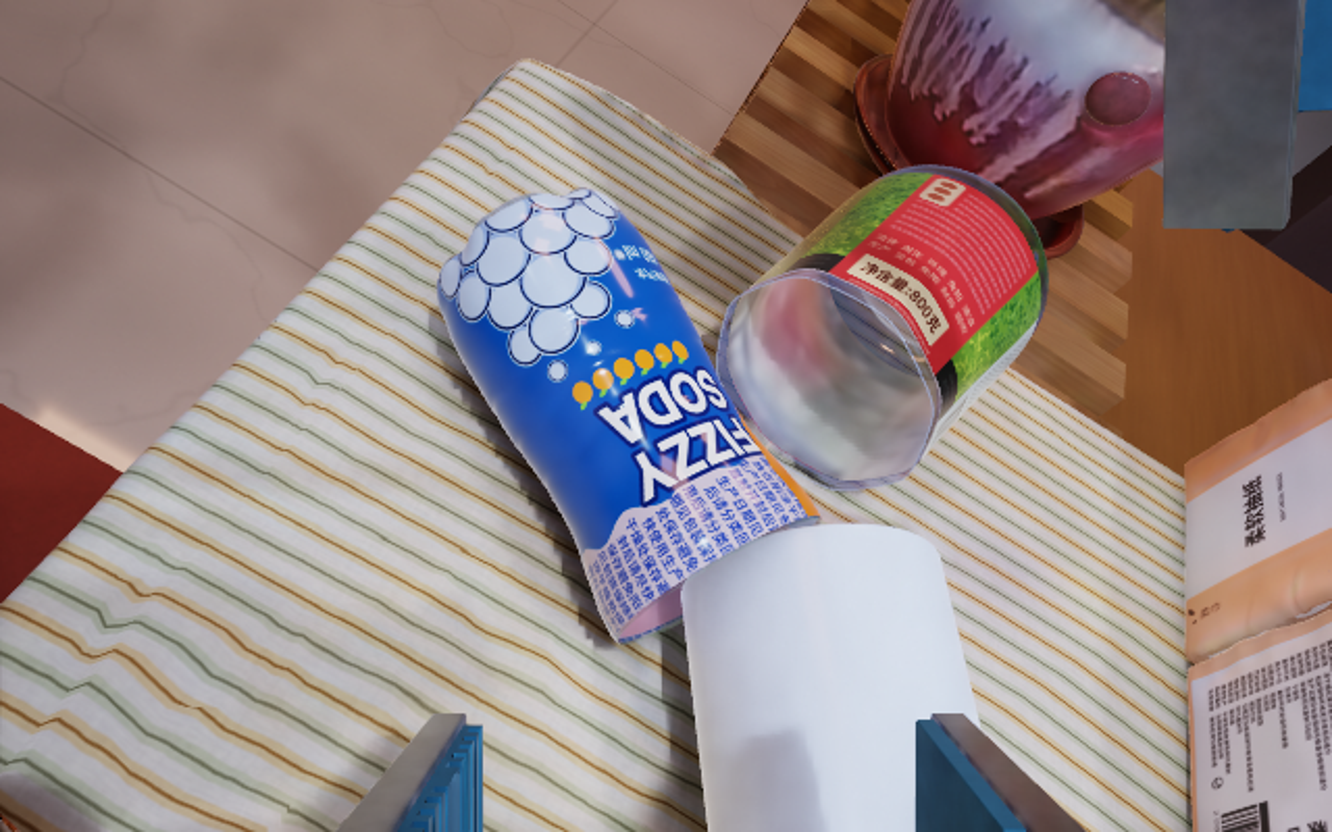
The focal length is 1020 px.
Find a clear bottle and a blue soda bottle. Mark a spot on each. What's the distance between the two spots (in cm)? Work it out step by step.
Clear bottle: pixel (858, 387), depth ≈ 40.7 cm
Blue soda bottle: pixel (592, 319), depth ≈ 28.0 cm
Offset across the image ≈ 9.8 cm
Depth offset = 40.7 - 28.0 = 12.7 cm
Distance = √(offset across the image² + depth offset²) = √(9.8² + 12.7²) = 16.0 cm
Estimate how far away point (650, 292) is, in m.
0.291
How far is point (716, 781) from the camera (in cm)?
25.3
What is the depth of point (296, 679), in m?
0.259
